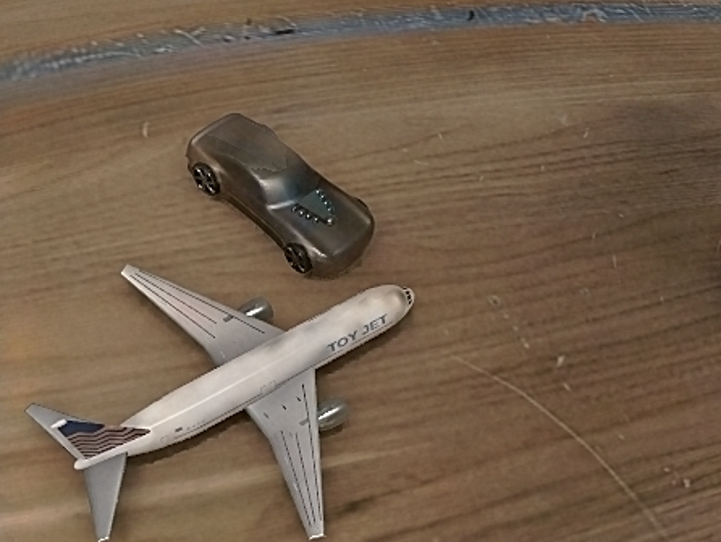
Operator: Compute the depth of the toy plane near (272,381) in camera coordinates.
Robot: 29.9 cm
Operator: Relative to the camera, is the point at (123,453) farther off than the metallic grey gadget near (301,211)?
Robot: No
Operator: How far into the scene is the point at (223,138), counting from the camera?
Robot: 36.6 cm
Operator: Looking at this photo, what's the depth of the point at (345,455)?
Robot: 31.0 cm
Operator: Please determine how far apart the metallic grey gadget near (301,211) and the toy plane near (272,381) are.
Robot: 8.3 cm
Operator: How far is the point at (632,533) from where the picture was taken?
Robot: 31.0 cm
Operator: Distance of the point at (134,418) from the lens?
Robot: 28.0 cm
